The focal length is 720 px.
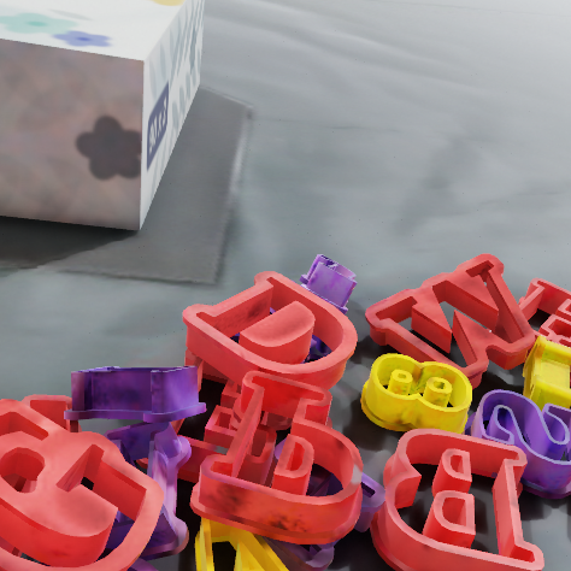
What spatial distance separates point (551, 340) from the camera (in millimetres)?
191

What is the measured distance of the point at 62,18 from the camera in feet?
0.72

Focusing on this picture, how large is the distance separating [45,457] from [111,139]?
0.12 metres

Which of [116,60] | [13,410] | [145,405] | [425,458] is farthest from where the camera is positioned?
[116,60]

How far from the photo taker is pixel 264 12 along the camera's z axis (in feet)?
1.63

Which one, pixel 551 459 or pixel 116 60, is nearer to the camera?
pixel 551 459

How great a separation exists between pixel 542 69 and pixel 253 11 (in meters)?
0.20

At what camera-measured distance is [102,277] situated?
0.20m

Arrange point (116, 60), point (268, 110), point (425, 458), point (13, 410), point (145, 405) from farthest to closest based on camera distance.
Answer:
point (268, 110) > point (116, 60) > point (425, 458) > point (145, 405) > point (13, 410)

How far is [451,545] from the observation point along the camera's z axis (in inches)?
5.22

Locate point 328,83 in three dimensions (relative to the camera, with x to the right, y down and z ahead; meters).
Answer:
(0.023, -0.108, 0.380)

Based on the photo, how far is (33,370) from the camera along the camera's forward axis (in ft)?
0.56

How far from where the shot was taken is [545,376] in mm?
179

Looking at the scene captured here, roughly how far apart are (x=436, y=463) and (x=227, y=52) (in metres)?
0.31

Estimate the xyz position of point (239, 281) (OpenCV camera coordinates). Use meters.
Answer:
(-0.014, -0.001, 0.212)

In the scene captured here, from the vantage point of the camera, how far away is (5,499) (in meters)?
0.11

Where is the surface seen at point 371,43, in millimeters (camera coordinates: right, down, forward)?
(56, -158, 461)

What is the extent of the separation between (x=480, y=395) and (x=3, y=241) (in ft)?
0.47

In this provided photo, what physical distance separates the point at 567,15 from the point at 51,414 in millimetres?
629

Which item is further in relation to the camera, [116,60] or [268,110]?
[268,110]

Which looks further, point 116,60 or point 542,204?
point 542,204

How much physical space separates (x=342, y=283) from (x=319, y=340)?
0.02 metres

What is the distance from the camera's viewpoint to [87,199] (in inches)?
8.67
